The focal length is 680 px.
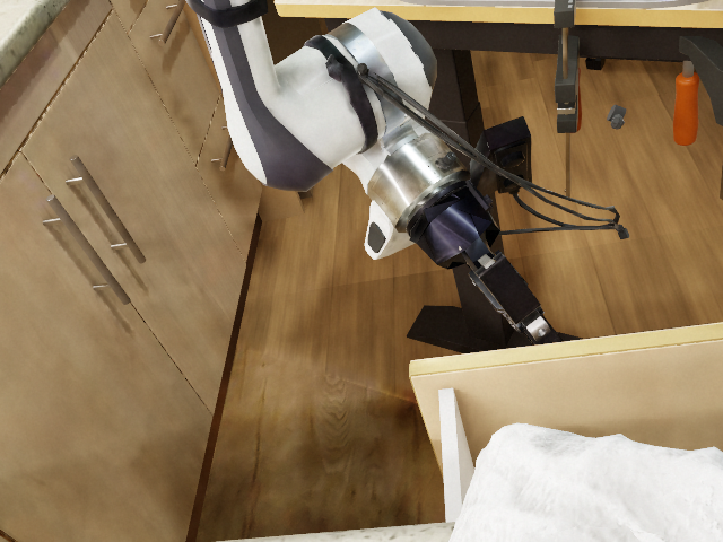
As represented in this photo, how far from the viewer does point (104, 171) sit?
3.571 feet

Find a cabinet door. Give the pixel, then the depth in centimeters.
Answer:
(159,250), 122.6 centimeters

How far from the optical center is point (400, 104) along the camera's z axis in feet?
1.718

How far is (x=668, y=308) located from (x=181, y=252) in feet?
3.202

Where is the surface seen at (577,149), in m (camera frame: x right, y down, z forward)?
(0.574, -0.323, 1.801)

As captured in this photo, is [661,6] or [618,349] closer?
[618,349]

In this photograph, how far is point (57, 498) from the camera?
86.8 centimetres

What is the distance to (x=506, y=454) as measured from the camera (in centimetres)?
24.8

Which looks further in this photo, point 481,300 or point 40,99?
point 481,300

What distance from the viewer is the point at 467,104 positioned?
0.925 meters

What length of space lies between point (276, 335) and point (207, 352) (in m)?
0.268

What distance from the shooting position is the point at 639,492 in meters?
0.217

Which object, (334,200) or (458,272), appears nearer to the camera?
(458,272)

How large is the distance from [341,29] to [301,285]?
1174 millimetres

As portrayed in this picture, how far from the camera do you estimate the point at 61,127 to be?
996 millimetres

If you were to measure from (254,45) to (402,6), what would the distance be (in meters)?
0.347

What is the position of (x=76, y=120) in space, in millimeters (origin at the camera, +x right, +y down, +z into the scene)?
(-426, -225, 1034)

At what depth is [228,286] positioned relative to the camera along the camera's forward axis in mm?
1505
